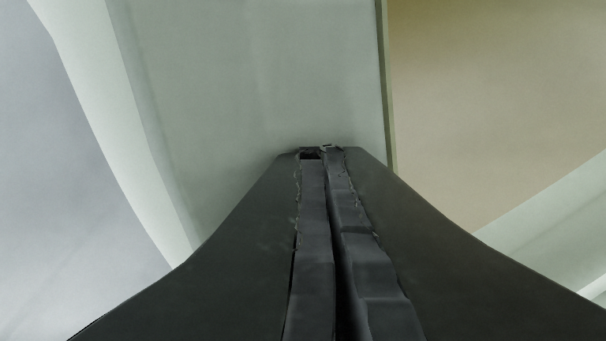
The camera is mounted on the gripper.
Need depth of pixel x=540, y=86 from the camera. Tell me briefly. Estimated at 278 mm.
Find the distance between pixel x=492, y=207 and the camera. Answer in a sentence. It's roughly 225 mm from the lens.
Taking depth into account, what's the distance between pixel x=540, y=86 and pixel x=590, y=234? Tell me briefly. About 107 mm.
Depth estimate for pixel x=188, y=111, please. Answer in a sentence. It's 73 mm away.
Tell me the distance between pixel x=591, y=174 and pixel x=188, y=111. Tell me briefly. roughly 199 mm
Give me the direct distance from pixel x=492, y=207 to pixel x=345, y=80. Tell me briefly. Somewhere around 163 mm.
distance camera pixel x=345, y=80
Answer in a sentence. It's roughly 76 mm from the lens.
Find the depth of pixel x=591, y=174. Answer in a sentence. Its depth is about 231 mm.
